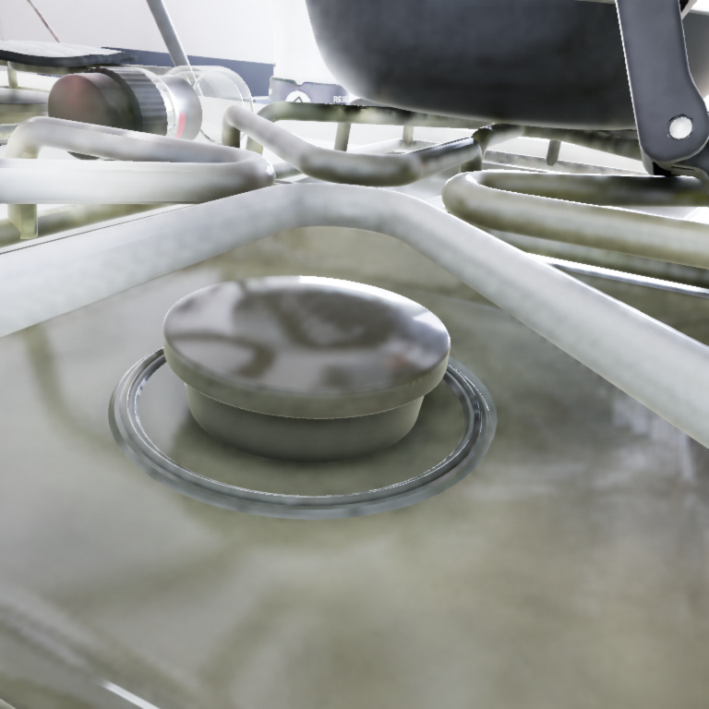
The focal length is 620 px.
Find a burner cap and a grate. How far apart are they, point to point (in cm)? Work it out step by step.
Burner cap: pixel (346, 339), depth ≈ 12.7 cm
Grate: pixel (500, 247), depth ≈ 8.3 cm
Gap across the image ≈ 2.4 cm
Depth gap = 12.7 - 8.3 = 4.4 cm
Straight-line distance = √(gap across the image² + depth gap²) = √(2.4² + 4.4²) = 5.0 cm
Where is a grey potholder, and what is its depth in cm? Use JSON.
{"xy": [64, 56], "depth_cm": 40.3}
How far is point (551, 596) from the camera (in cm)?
9.7
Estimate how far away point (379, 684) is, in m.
0.080
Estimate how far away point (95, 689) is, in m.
0.073
